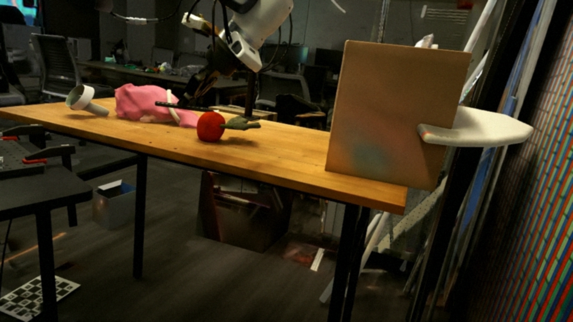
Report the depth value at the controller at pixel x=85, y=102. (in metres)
1.08 meters
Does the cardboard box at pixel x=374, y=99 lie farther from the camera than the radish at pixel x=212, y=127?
no
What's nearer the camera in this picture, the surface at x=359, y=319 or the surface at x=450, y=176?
the surface at x=450, y=176
